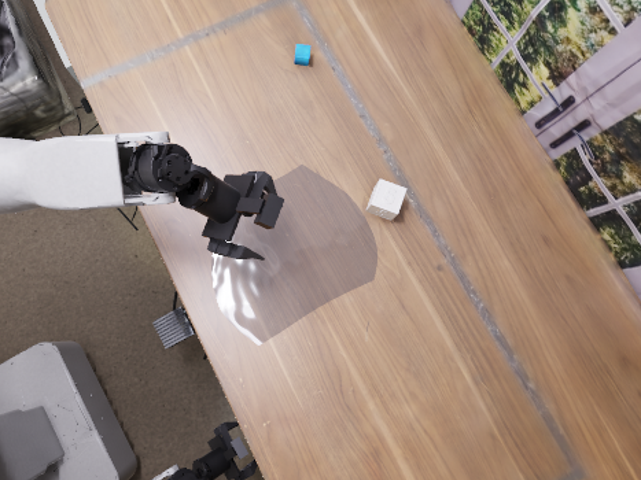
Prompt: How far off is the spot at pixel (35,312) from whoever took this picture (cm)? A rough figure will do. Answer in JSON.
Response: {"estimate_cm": 163}

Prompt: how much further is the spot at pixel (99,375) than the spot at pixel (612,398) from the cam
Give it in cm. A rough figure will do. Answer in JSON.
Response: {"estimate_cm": 72}

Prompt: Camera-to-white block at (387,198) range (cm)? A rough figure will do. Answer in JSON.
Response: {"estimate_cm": 87}

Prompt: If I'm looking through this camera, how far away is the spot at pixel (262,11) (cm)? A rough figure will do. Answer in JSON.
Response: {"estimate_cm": 97}

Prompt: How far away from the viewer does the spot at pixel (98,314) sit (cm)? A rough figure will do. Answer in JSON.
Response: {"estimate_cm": 165}

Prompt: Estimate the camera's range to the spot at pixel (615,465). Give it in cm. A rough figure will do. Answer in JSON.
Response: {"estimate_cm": 87}

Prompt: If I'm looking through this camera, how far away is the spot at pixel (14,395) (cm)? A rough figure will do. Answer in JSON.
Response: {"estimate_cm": 135}

